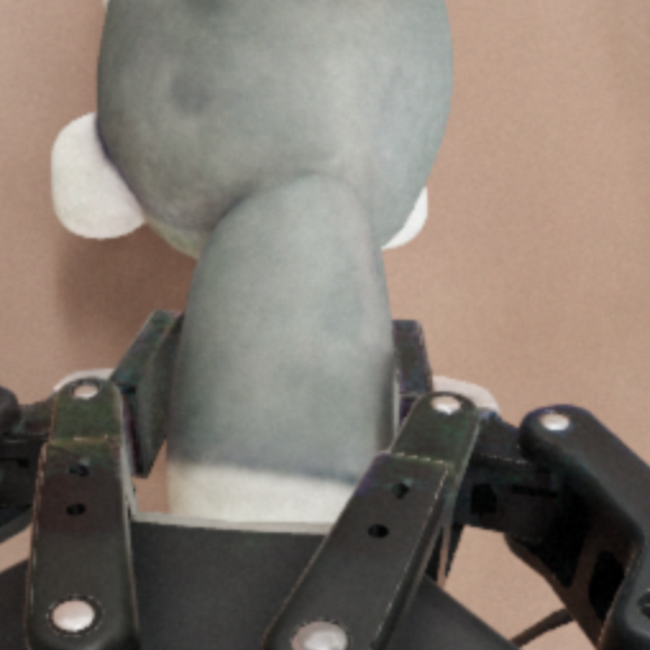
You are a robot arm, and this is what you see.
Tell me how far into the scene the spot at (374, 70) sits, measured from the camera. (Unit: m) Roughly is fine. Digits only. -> 0.16
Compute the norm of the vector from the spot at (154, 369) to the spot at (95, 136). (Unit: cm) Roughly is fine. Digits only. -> 8
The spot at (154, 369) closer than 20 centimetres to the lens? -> yes
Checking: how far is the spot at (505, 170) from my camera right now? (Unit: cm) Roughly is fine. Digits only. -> 34
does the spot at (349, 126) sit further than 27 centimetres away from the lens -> no
